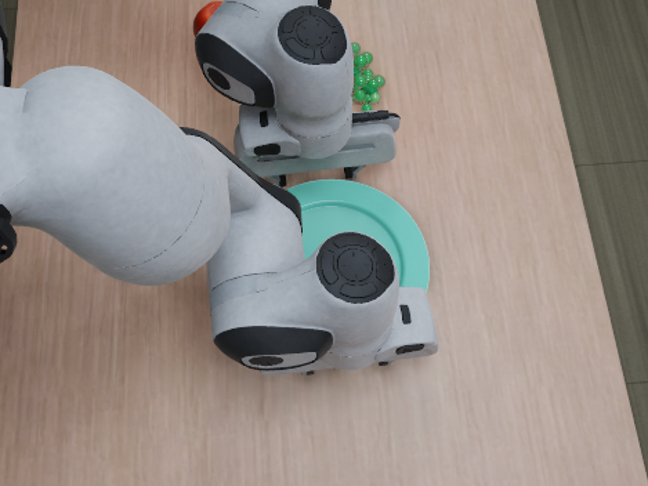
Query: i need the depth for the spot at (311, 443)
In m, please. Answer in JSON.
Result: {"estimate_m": 0.984}
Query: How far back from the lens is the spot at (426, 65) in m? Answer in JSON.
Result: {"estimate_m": 1.207}
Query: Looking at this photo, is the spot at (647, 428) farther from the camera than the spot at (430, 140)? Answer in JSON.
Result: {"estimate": true}
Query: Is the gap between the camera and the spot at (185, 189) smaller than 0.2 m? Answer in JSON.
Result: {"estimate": false}
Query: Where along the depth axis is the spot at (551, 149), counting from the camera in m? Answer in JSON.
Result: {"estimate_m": 1.148}
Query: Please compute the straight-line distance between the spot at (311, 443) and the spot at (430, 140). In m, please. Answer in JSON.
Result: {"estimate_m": 0.437}
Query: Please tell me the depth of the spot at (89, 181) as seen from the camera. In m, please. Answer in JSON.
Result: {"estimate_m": 0.487}
